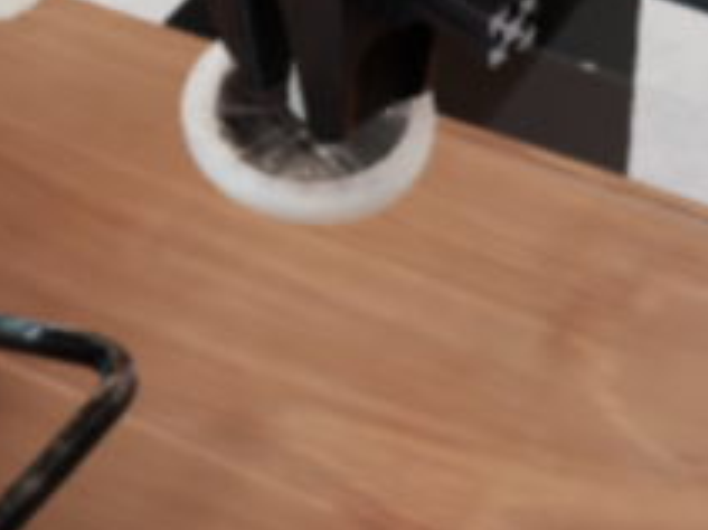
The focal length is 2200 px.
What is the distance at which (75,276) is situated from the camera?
0.567 meters

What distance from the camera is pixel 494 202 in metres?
0.582

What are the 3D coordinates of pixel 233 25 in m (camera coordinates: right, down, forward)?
(-0.022, -0.044, 0.410)

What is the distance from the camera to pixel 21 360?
54.7cm

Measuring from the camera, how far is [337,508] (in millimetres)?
510

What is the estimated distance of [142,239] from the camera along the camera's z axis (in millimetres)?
576

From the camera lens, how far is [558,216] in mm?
577

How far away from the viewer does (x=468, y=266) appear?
0.565m

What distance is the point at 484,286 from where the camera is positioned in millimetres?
560

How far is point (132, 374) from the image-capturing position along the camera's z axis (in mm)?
483
